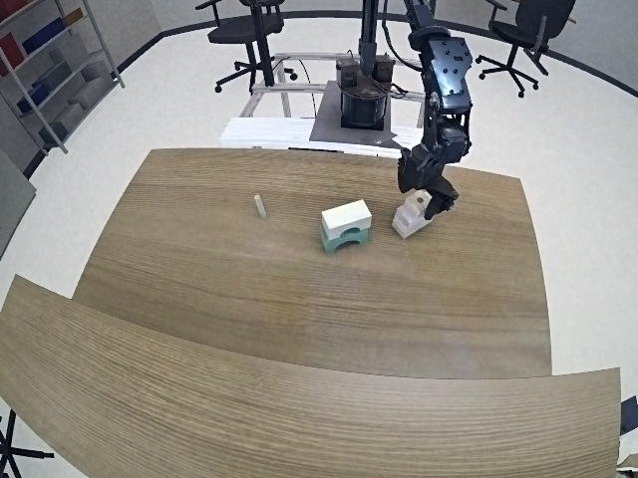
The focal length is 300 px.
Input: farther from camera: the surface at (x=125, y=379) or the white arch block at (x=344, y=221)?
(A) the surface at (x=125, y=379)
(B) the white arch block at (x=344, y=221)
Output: (B) the white arch block at (x=344, y=221)
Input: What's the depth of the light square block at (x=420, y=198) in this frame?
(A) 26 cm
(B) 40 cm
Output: (B) 40 cm
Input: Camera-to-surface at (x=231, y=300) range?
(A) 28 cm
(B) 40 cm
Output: (B) 40 cm
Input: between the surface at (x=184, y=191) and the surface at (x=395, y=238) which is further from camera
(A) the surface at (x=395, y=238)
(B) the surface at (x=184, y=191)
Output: (B) the surface at (x=184, y=191)
